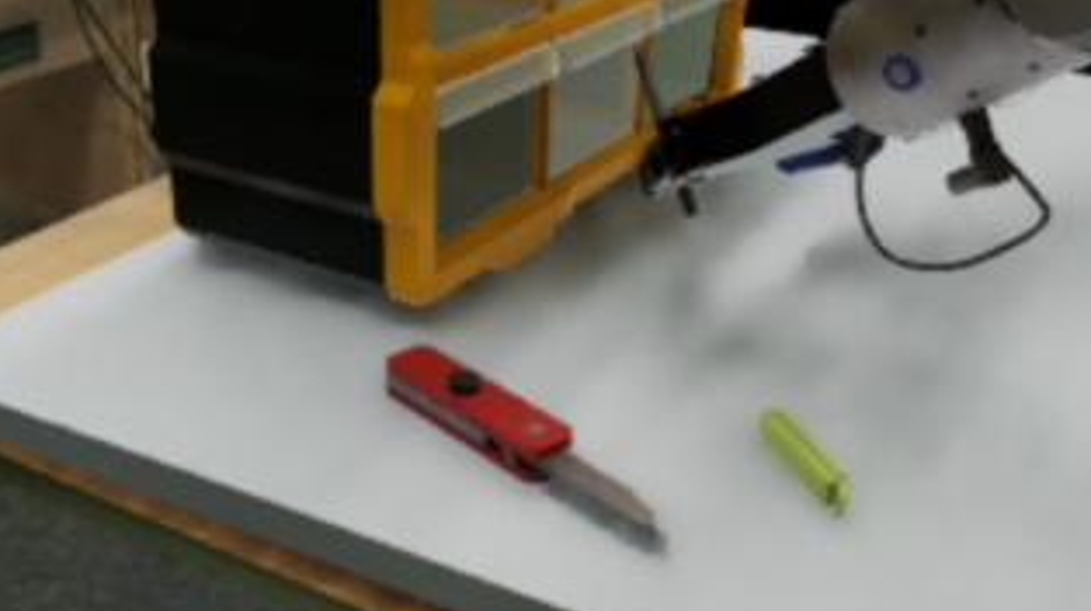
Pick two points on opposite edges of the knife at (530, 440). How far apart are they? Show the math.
Actual size ≈ 2.9 cm
Edges: (511, 474), (547, 413)
Size in pixels = √((547 - 511)² + (474 - 413)²) = 71 px
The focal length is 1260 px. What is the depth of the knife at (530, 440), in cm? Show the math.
Depth = focal length × actual size / size in pixels = 1260 × 2.9 / 71 = 51.5 cm
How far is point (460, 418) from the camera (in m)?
0.50
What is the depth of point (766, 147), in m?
0.51
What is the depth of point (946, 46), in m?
0.41
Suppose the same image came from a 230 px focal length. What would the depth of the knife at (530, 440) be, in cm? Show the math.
Depth = focal length × actual size / size in pixels = 230 × 2.9 / 71 = 9.4 cm
